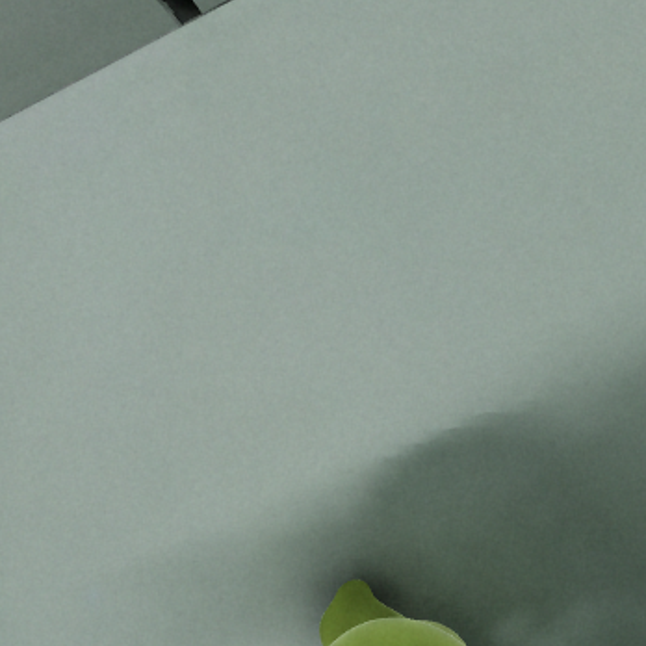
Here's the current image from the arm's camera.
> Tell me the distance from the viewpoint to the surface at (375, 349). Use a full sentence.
The surface at (375, 349) appears at a camera distance of 6.2 inches.
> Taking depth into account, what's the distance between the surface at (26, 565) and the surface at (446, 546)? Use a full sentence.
The estimated distance from the surface at (446, 546) to the surface at (26, 565) is 4.7 inches.
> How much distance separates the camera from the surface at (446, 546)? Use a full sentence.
From where the picture was taken, the surface at (446, 546) is about 5.9 inches away.
